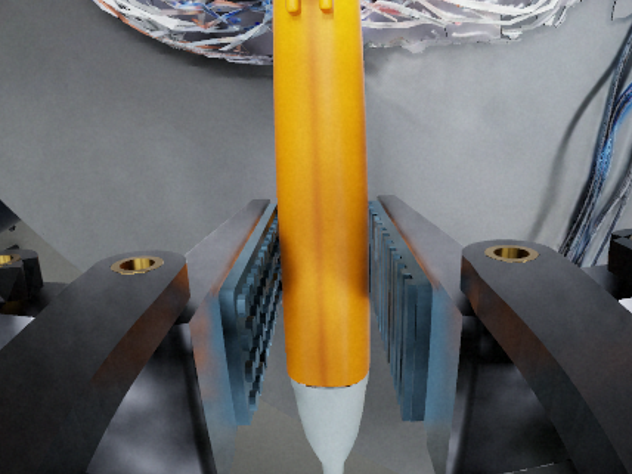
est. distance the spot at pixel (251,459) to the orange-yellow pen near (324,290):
57.1 inches
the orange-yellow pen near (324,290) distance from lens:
4.0 inches
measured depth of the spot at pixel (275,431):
50.6 inches
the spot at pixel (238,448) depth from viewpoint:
52.3 inches
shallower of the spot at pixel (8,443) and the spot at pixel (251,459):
the spot at pixel (8,443)
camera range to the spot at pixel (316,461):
52.5 inches
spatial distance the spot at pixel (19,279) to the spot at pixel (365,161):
2.9 inches
